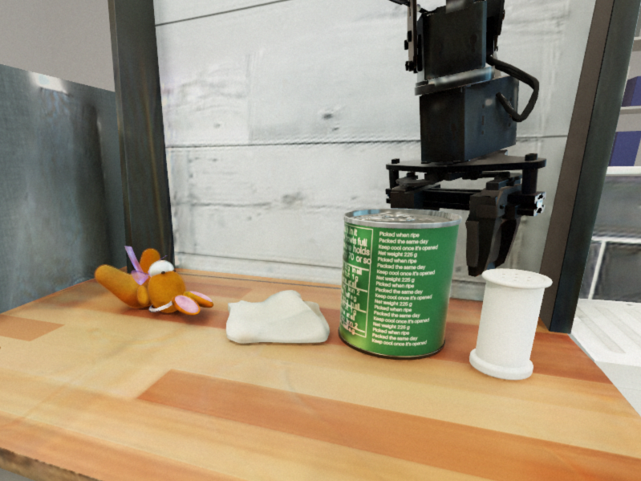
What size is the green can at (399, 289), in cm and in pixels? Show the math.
Actual size ≈ 7.7 cm
Edge pixels: (396, 359), (402, 223)
Size in pixels = √((402 - 396)² + (359 - 223)²) = 136 px
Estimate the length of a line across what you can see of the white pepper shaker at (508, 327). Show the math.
Actual size ≈ 5.7 cm
Edge pixels: (500, 378), (518, 270)
Size in pixels = √((518 - 500)² + (378 - 270)²) = 109 px
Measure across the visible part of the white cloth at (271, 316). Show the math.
Actual size ≈ 6.6 cm
Edge pixels: (228, 316), (324, 316)
Size in pixels = 324 - 228 = 96 px
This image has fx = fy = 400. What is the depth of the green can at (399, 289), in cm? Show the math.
Distance = focal length · actual size / size in pixels = 400 · 7.7 / 136 = 22.6 cm
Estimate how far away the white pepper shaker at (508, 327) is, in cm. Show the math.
Distance = focal length · actual size / size in pixels = 400 · 5.7 / 109 = 20.9 cm
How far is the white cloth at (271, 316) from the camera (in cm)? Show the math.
Distance = focal length · actual size / size in pixels = 400 · 6.6 / 96 = 27.5 cm
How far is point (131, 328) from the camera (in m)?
0.276
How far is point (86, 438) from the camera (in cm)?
16.6
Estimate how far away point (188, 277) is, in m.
0.394
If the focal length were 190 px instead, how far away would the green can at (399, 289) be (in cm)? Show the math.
Distance = focal length · actual size / size in pixels = 190 · 7.7 / 136 = 10.8 cm
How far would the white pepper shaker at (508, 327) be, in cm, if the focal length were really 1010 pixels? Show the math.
Distance = focal length · actual size / size in pixels = 1010 · 5.7 / 109 = 52.8 cm
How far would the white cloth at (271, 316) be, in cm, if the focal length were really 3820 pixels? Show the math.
Distance = focal length · actual size / size in pixels = 3820 · 6.6 / 96 = 262.6 cm
